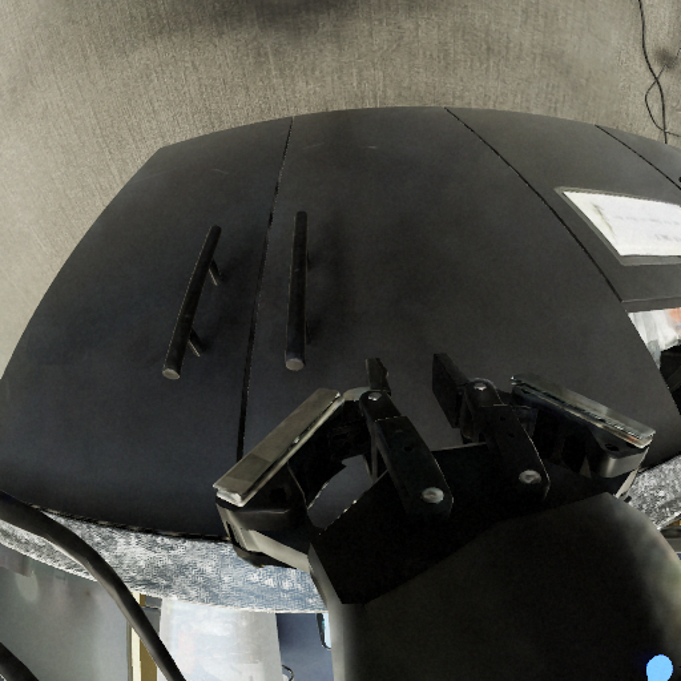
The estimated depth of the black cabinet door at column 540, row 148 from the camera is 44.2 cm.
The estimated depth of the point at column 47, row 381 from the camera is 24.1 cm.
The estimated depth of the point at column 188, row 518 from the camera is 16.8 cm.
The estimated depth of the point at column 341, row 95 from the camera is 65.3 cm.
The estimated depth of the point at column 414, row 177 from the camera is 37.8 cm.
